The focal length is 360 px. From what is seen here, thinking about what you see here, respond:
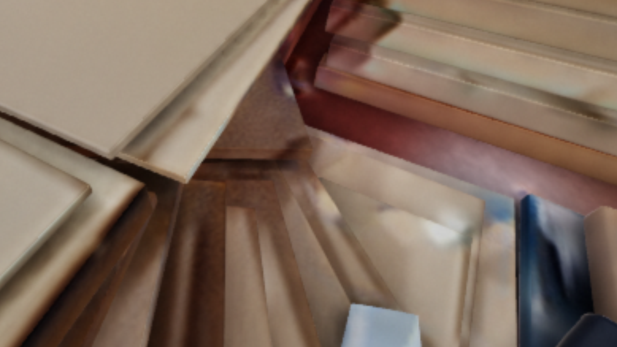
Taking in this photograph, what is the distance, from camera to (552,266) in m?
0.157

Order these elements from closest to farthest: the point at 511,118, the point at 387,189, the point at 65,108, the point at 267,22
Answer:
the point at 65,108 < the point at 267,22 < the point at 387,189 < the point at 511,118

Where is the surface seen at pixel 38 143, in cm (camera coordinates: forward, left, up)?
(7.5, 6.2, 0.7)

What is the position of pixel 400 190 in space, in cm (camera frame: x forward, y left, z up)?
(16.1, -3.7, -0.6)

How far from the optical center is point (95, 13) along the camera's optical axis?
0.094 metres

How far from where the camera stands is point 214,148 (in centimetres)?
12.6

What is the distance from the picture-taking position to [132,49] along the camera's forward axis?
0.278ft

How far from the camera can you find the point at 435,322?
0.130 meters

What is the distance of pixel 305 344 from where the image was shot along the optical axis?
0.105 meters

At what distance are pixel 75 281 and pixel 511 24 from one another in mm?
190

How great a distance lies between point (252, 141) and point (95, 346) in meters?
0.076

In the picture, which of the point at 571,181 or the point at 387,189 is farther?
the point at 571,181

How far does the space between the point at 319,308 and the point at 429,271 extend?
4.5cm

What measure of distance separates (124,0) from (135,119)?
5.4 centimetres

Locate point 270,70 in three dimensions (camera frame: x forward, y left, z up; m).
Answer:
(0.149, 0.017, 0.045)

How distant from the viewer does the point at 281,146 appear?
0.425ft

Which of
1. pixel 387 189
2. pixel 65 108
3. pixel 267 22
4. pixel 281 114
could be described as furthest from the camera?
pixel 387 189

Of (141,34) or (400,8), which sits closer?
(141,34)

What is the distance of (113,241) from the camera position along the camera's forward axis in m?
0.069

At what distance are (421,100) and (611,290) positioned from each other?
0.101 m

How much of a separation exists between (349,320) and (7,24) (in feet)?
0.422

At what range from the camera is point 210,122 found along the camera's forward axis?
7.8 centimetres

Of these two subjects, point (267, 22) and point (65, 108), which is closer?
point (65, 108)
